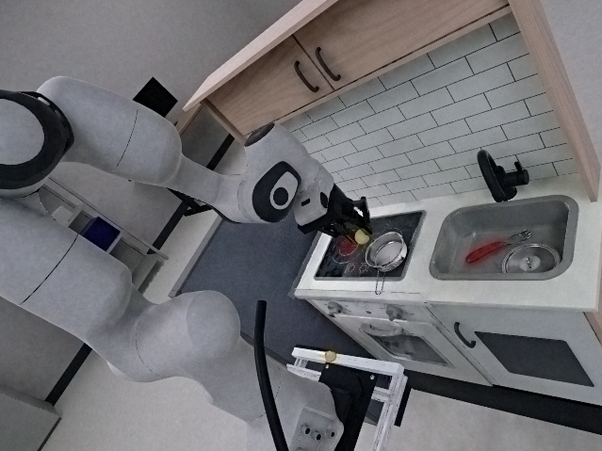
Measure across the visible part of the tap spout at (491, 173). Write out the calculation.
Actual size: about 9.7 cm
Edges: (481, 149), (503, 201)
Apparent size = sqrt((503 - 481)^2 + (201 - 149)^2) = 56 px
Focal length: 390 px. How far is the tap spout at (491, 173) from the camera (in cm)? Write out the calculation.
Distance = focal length * actual size / apparent size = 390 * 9.7 / 56 = 67.6 cm
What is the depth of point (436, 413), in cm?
130.3
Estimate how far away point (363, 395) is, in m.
0.737
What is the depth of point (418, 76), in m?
0.681
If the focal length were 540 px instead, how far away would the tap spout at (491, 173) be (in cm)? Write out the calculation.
Distance = focal length * actual size / apparent size = 540 * 9.7 / 56 = 93.5 cm
